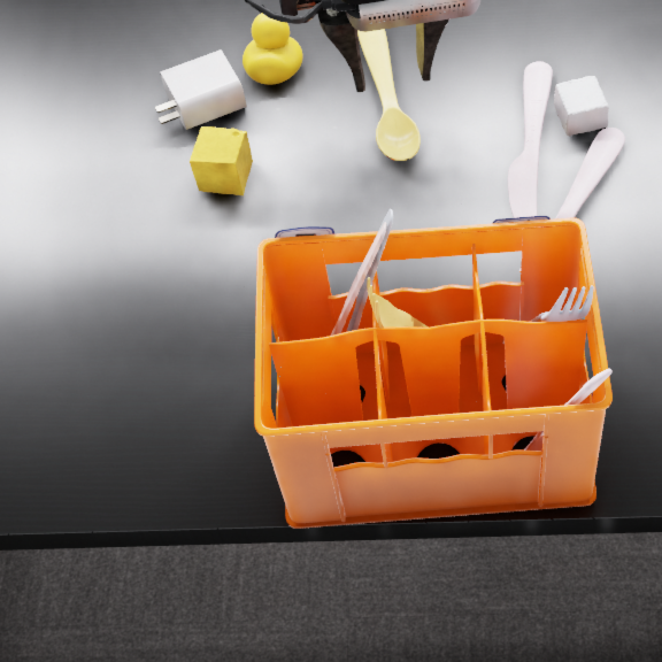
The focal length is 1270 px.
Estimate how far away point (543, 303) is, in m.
0.838
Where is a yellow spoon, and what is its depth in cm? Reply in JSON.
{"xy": [374, 44], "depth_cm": 101.8}
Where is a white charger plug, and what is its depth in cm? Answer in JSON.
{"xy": [213, 83], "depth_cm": 96.5}
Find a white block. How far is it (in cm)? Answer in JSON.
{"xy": [571, 100], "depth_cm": 95.9}
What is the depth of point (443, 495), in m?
0.781
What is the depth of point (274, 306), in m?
0.776
